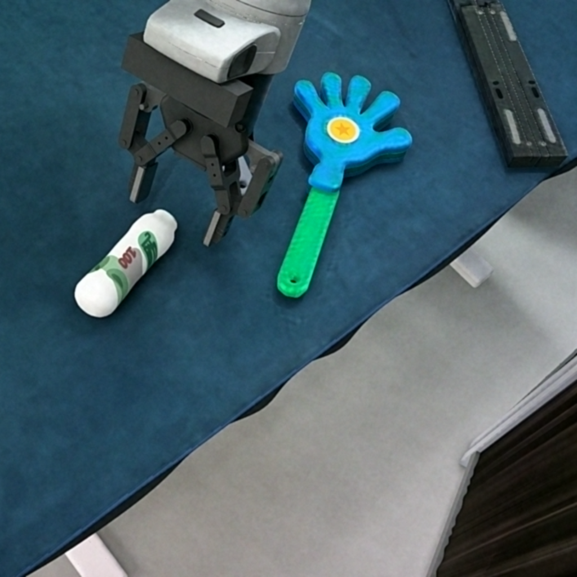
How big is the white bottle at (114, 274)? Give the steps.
Real span ≈ 11.2 cm
Endpoints: (83, 310), (169, 213)
Apparent span = √((169 - 83)² + (310 - 213)²) = 130 px
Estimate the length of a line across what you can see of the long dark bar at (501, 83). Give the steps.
Real span ≈ 6.1 cm
Endpoints: (480, 91), (532, 73)
Apparent span = √((532 - 480)² + (91 - 73)²) = 55 px
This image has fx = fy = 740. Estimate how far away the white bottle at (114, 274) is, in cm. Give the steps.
Distance from the camera = focal length · real span / apparent span = 740 · 11.2 / 130 = 63.8 cm
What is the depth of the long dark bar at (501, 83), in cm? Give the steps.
Distance from the camera = focal length · real span / apparent span = 740 · 6.1 / 55 = 82.1 cm
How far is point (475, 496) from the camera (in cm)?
120.3
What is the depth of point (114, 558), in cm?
120.8
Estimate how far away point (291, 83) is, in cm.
78.6
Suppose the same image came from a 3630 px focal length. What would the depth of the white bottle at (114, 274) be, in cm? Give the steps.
Distance from the camera = focal length · real span / apparent span = 3630 · 11.2 / 130 = 312.7 cm
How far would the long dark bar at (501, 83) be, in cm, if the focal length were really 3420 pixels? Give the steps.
Distance from the camera = focal length · real span / apparent span = 3420 · 6.1 / 55 = 379.3 cm
